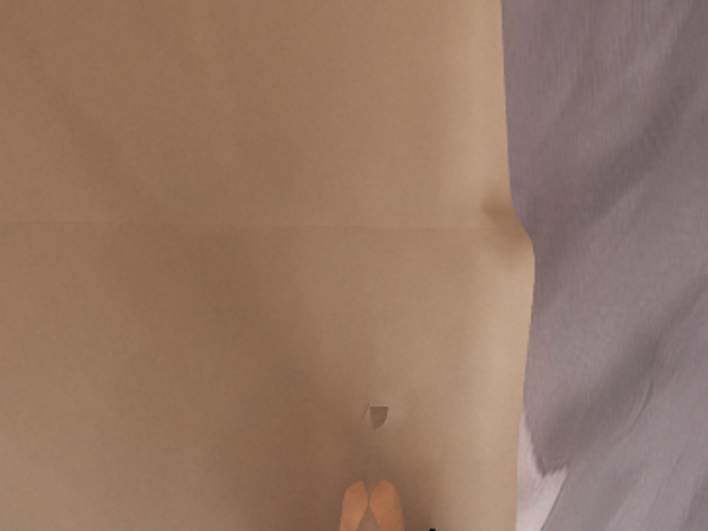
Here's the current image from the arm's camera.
Q: Camera distance of the spot at column 389, row 228? [cm]
A: Approx. 9.1 centimetres
Q: Please give distance of the spot at column 137, row 154 from the spot at column 49, row 463. [cm]
A: Approx. 4.1 centimetres
Q: Along the viewing direction, how far away is the spot at column 485, row 389? [cm]
A: Approx. 9.6 centimetres
